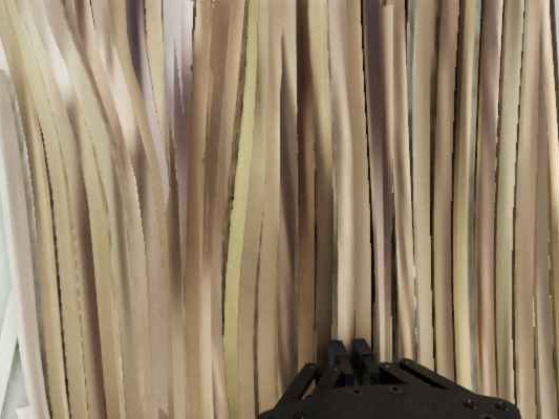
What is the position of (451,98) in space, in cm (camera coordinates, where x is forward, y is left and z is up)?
(17.6, -8.7, 5.6)

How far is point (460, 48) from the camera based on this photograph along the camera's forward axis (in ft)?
0.57

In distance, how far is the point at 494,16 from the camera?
0.17 meters

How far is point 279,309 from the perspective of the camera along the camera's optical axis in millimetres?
185

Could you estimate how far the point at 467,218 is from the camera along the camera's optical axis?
0.18m

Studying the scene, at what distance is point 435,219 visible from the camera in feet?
0.59

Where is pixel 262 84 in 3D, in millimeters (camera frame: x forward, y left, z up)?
(176, 8, 63)

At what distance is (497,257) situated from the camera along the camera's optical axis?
18.2 cm

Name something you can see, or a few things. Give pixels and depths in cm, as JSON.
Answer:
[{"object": "pale beige strip", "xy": [346, 332], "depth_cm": 18.3}]

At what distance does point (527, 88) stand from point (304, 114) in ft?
0.36

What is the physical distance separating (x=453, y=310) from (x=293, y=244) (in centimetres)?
9.5

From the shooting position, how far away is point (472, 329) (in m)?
0.19

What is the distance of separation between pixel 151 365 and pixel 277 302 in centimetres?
7.3

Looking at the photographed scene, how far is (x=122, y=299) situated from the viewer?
185 millimetres

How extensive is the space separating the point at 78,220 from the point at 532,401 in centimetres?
25.8
